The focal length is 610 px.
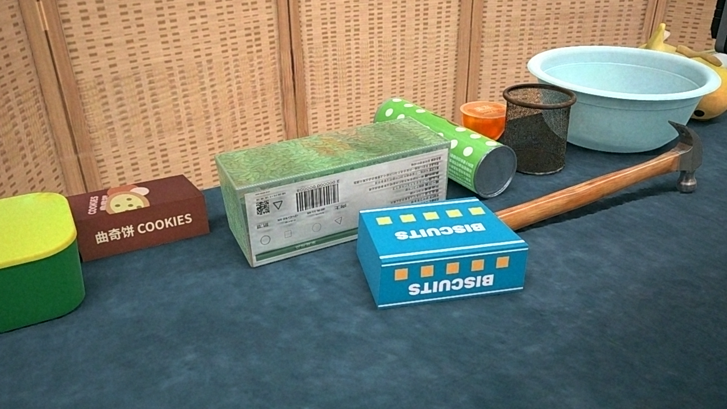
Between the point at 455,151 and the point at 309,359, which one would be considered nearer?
the point at 309,359

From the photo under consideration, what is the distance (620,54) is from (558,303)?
1.959 ft

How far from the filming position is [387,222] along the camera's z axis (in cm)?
60.9

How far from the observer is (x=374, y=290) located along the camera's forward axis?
0.584 m

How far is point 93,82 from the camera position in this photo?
107.2 cm

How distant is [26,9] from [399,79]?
0.787 metres

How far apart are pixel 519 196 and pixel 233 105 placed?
694 millimetres

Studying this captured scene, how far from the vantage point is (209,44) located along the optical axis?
46.09 inches

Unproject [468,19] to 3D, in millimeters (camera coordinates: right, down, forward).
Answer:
(251, -444, 1460)

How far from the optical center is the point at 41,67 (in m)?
0.994

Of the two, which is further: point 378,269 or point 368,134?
point 368,134

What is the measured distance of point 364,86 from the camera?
1.406 meters

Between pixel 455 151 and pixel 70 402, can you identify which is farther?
pixel 455 151

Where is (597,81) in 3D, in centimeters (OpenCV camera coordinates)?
(39.4, -20.7, 102.4)

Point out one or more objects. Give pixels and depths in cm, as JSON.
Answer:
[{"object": "light blue basin", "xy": [608, 83], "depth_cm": 102.1}, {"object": "green container", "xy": [33, 283], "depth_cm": 53.6}, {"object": "brown snack box", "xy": [104, 215], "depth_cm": 63.7}, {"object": "mesh pen holder", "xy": [527, 163], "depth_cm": 81.9}, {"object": "blue snack box", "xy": [439, 236], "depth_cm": 58.6}]

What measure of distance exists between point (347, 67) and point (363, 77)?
49 millimetres

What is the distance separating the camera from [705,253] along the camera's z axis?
0.651 meters

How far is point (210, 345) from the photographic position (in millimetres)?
531
